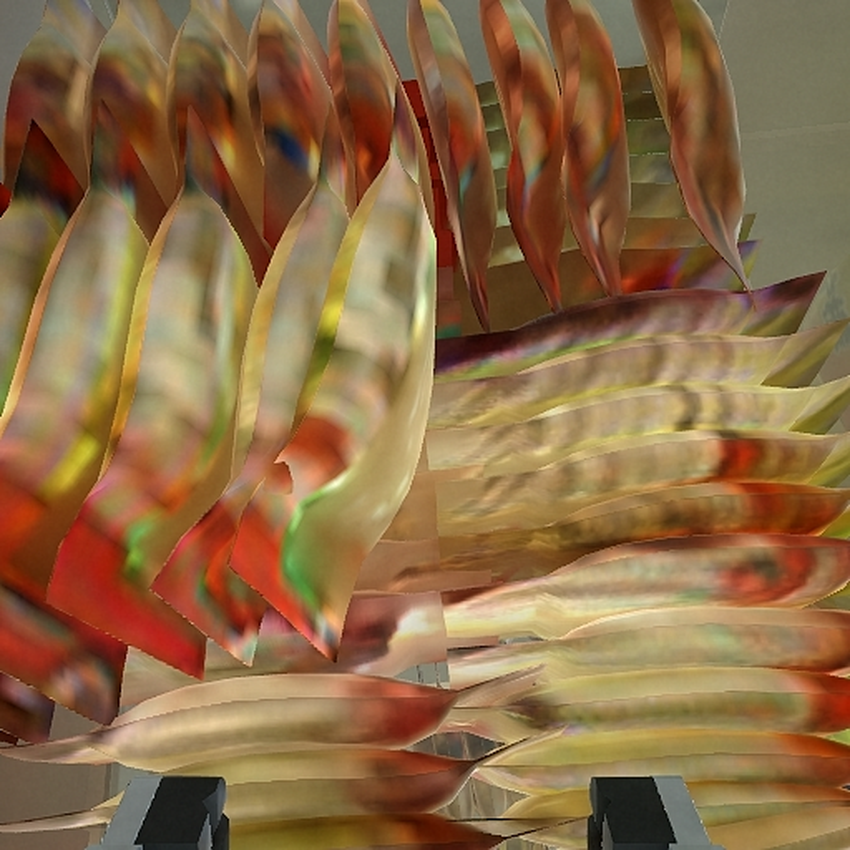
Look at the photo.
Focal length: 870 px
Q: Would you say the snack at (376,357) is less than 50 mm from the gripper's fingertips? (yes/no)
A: No
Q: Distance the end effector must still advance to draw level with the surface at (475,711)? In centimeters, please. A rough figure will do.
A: 5 cm
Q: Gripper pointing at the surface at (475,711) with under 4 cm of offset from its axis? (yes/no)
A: Yes
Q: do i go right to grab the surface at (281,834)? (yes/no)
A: No
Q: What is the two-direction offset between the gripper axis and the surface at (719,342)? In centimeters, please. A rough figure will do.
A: 8 cm right; 6 cm up
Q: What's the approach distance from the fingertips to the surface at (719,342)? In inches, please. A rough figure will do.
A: 4 in
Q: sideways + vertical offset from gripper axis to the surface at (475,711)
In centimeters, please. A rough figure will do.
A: 1 cm right; 2 cm down
